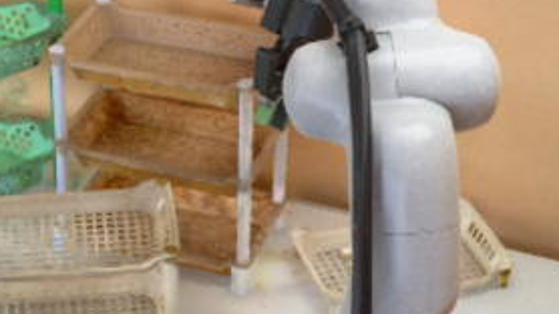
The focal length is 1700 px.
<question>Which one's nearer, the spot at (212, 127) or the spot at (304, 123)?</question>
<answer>the spot at (304, 123)</answer>
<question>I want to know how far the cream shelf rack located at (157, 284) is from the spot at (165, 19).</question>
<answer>0.38 m</answer>
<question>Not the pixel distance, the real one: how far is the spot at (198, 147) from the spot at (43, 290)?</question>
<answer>0.31 m</answer>
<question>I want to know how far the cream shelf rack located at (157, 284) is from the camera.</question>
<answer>2.42 m</answer>
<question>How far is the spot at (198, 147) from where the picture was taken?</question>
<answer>2.50 m</answer>
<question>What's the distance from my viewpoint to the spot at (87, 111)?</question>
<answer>2.49 m</answer>
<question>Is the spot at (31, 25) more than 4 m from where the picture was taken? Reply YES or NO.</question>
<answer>NO</answer>
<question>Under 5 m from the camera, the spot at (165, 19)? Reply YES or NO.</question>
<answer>YES</answer>
